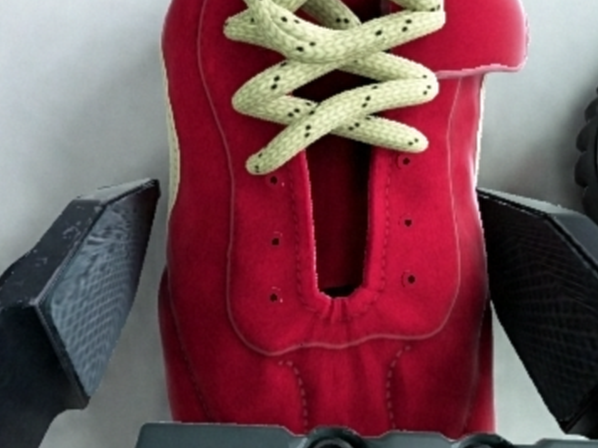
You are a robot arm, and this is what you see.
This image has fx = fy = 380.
The surface at (202, 281) has a depth from the camera of 74 mm.
The camera is separated from the surface at (278, 272) by 70 mm.
From the viewpoint of this photo, the surface at (229, 440) is 27 mm away.
Measured in 3D, the distance from the surface at (202, 281) to the surface at (158, 224) is 48 mm.
For the surface at (363, 411) versus the surface at (158, 224), closer to the camera is the surface at (363, 411).
Taking depth into account, the surface at (118, 126) and the surface at (229, 440) are 115 mm apart.
